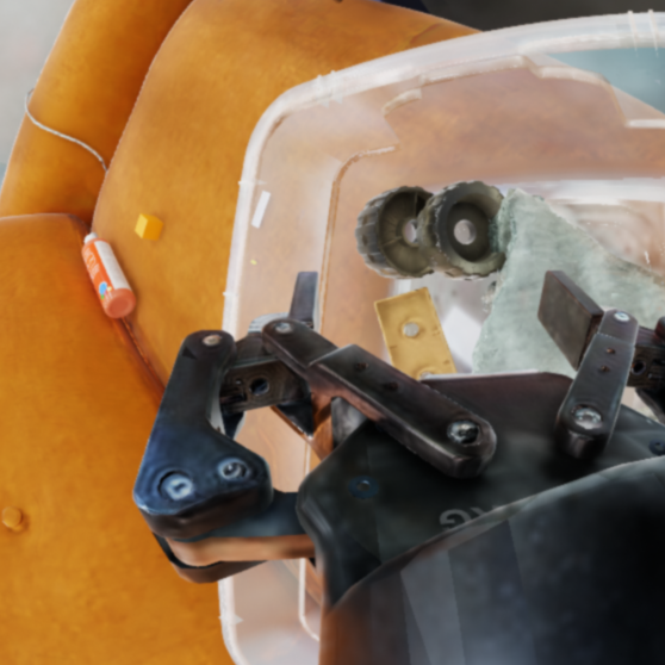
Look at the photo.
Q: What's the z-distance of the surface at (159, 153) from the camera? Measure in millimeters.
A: Approx. 541 mm
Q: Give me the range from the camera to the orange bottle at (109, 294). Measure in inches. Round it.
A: Approx. 21 in
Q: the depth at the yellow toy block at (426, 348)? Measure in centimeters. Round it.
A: Approx. 29 cm
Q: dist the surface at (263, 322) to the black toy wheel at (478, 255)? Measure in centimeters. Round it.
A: Approx. 18 cm
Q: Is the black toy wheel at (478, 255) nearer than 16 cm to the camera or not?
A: No
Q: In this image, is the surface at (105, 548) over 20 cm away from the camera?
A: Yes
